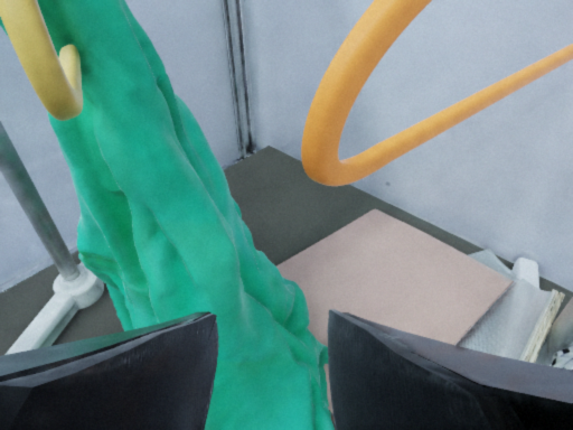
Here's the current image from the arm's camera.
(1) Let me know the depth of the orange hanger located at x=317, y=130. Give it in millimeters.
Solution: 95 mm.
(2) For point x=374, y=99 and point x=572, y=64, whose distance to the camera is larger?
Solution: Point x=374, y=99.
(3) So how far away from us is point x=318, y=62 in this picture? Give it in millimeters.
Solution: 645 mm.
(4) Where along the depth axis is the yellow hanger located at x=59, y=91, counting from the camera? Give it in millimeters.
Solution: 94 mm.
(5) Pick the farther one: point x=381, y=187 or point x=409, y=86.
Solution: Point x=381, y=187.
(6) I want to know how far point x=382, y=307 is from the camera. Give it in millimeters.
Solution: 487 mm.
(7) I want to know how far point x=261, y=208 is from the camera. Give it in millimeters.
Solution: 678 mm.
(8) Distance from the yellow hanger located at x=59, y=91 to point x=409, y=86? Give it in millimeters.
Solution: 542 mm.
